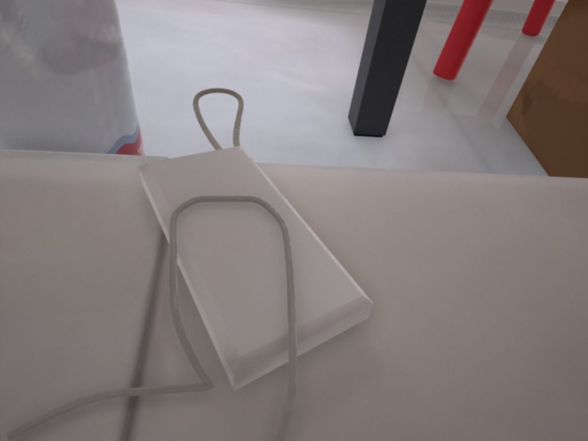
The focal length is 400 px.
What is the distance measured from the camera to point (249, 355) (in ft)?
0.46

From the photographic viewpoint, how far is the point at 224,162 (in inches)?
8.75

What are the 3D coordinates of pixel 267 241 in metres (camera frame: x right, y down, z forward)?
(-0.012, 0.010, 0.182)

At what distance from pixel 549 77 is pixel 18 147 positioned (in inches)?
24.07

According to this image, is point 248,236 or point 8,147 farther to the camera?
point 8,147

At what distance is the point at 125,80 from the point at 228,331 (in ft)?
0.69

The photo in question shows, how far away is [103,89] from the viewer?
0.26 meters

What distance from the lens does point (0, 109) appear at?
0.785 feet

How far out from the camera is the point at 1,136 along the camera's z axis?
0.839ft

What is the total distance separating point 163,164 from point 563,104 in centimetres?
52.1

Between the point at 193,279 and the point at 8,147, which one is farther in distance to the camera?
the point at 8,147

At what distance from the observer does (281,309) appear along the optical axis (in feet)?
0.51

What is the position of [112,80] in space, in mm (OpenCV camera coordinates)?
(-119, -91, 261)

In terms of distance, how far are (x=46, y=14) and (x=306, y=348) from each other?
0.22m

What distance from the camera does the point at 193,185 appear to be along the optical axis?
0.671 ft

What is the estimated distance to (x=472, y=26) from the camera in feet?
2.11

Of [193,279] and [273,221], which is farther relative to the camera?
[273,221]
